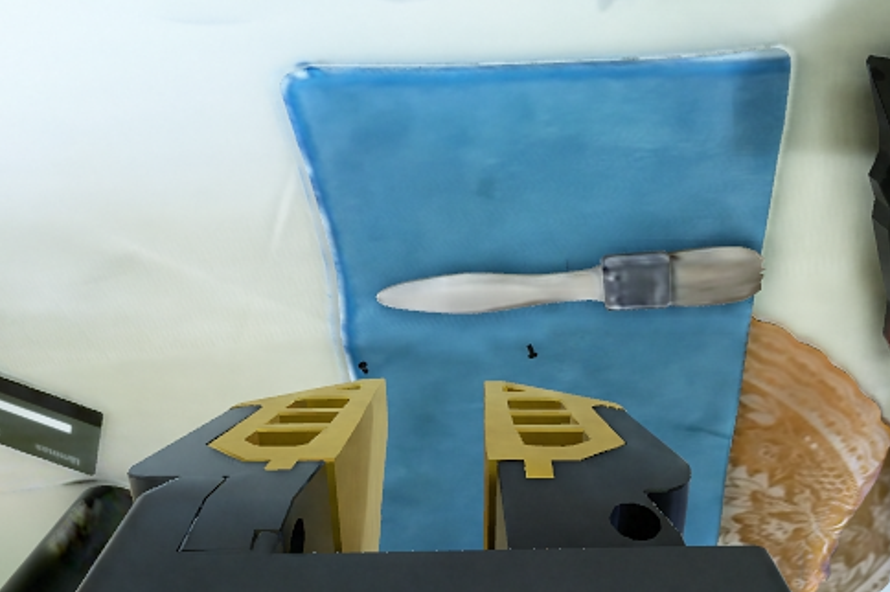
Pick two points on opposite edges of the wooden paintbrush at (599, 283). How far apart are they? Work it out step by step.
True size ≈ 16.1 cm
Edge pixels: (377, 299), (761, 272)
Apparent size = √((761 − 377)² + (299 − 272)²) = 385 px
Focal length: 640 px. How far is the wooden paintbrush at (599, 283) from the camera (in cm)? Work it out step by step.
Depth = focal length × true size ÷ apparent size = 640 × 16.1 ÷ 385 = 26.8 cm
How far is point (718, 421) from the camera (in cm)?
29.8
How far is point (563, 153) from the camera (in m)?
0.253
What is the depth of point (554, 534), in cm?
7.3
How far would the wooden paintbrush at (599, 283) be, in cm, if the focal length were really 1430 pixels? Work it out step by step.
Depth = focal length × true size ÷ apparent size = 1430 × 16.1 ÷ 385 = 59.8 cm
